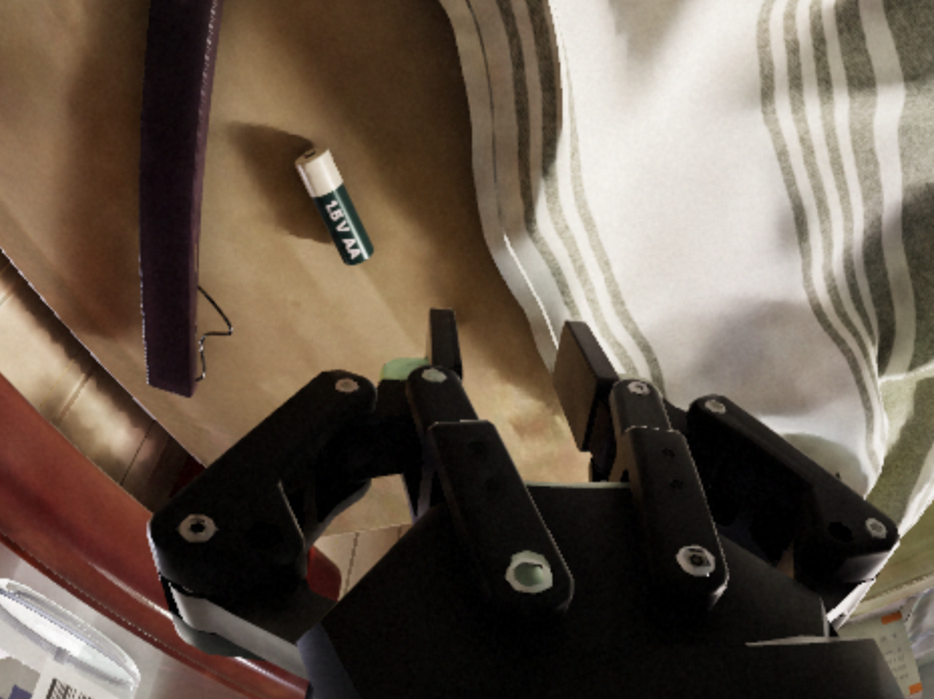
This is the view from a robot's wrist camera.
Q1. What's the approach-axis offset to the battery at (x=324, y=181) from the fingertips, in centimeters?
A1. Roughly 6.7 centimeters

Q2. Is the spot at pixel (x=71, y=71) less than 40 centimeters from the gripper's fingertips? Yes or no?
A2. Yes

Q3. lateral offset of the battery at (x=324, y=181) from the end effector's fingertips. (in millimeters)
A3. Left: 60 millimeters

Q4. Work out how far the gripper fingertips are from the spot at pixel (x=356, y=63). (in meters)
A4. Roughly 0.115 meters

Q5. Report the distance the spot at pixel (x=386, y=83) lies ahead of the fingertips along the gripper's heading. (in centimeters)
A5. Roughly 6.9 centimeters

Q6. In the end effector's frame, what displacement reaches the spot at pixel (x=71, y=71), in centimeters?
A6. Left: 17.4 centimeters; up: 9.1 centimeters; forward: 8.3 centimeters

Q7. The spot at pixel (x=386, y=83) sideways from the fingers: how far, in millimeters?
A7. Left: 36 millimeters

